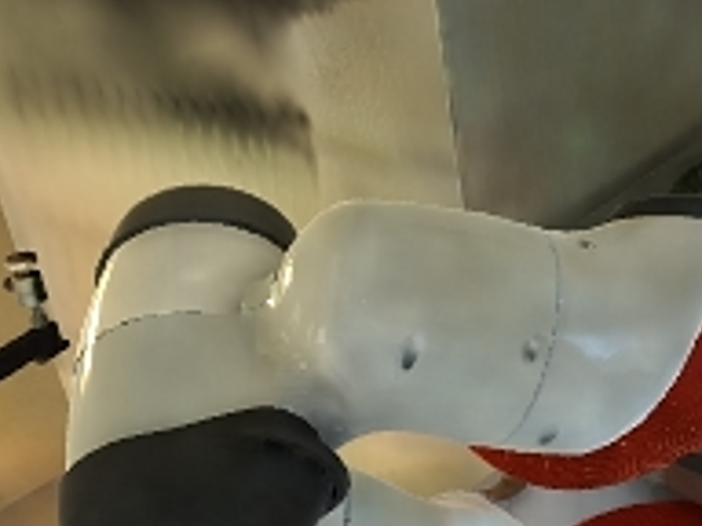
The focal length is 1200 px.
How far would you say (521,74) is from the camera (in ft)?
4.76

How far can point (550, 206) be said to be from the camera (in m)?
1.55

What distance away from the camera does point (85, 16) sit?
6.111 ft

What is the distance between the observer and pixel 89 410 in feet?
1.80

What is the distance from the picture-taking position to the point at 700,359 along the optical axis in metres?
1.10

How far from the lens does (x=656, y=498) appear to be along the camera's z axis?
58.12 inches

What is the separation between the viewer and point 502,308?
51.9cm

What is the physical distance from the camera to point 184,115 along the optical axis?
1.79 meters

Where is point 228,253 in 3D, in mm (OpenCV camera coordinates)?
(-54, -4, 592)

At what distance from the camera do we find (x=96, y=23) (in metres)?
1.85
